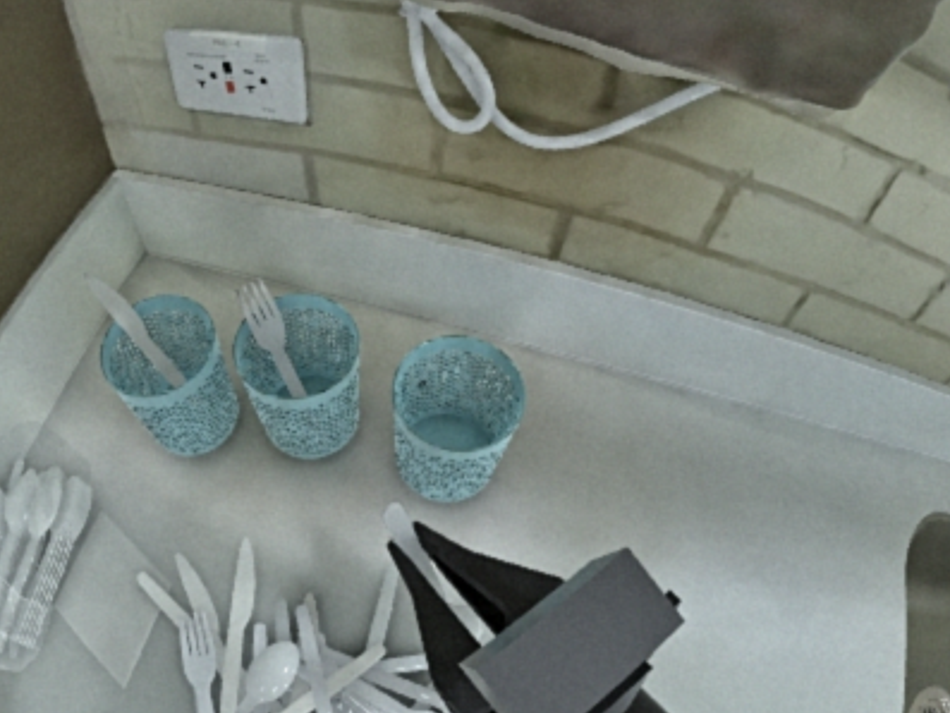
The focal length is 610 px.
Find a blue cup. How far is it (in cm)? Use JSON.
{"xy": [278, 407], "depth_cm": 41.2}
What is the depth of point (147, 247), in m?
0.60
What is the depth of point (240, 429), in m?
0.50
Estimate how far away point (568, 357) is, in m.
0.56
